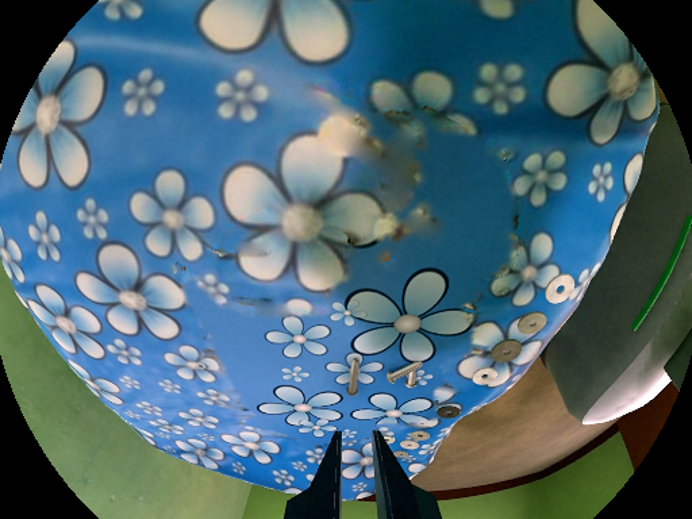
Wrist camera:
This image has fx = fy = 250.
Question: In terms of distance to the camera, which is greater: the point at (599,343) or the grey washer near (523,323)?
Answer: The point at (599,343).

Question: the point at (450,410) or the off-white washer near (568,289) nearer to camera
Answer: The off-white washer near (568,289).

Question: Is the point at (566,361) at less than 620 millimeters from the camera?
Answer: Yes.

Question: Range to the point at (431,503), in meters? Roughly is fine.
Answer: ~0.04 meters.

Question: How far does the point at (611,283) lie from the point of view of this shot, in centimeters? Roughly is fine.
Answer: ~20 centimeters.

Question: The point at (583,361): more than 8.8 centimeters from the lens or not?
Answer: Yes.

